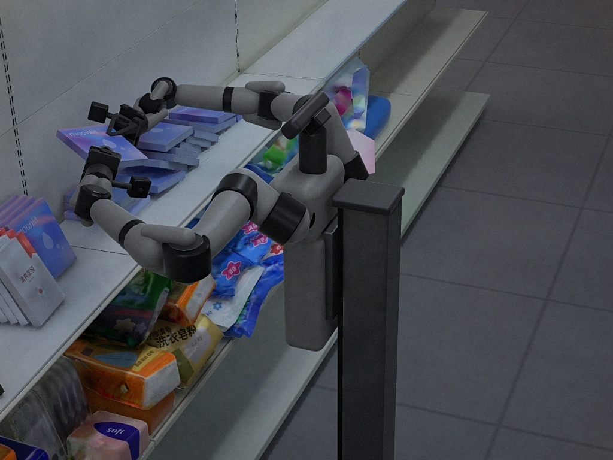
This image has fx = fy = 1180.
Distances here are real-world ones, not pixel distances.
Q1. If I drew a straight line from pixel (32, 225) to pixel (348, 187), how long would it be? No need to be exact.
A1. 68cm

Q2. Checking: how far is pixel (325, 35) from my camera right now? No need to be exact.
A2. 395cm

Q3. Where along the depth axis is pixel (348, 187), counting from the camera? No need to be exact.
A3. 248cm

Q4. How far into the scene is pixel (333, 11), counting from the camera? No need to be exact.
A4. 418cm

